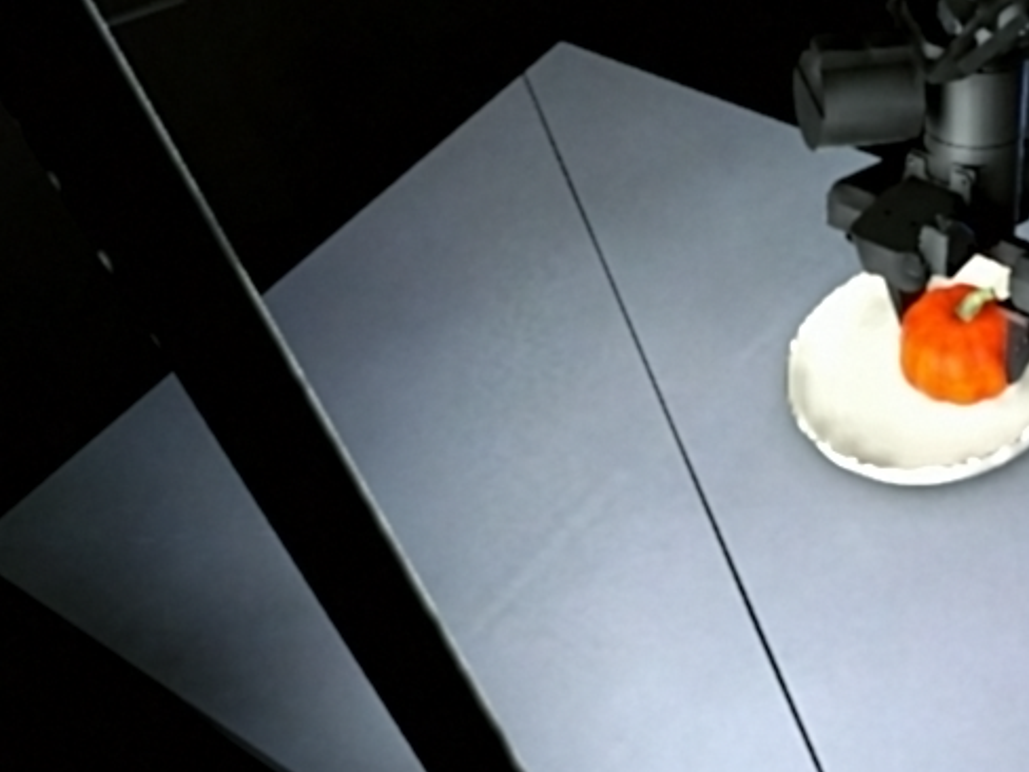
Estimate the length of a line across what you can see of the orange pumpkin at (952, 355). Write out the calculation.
Actual size ~ 7.6 cm
Edge pixels: (948, 287), (955, 407)
Size in the image = sqrt((955 - 948)**2 + (407 - 287)**2) = 120 px
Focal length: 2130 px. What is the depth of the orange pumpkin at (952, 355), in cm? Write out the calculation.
Depth = focal length * actual size / size in the image = 2130 * 7.6 / 120 = 134.9 cm
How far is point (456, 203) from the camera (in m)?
1.642
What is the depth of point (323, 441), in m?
0.492
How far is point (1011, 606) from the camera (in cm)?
126.7
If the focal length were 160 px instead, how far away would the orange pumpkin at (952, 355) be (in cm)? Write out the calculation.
Depth = focal length * actual size / size in the image = 160 * 7.6 / 120 = 10.1 cm
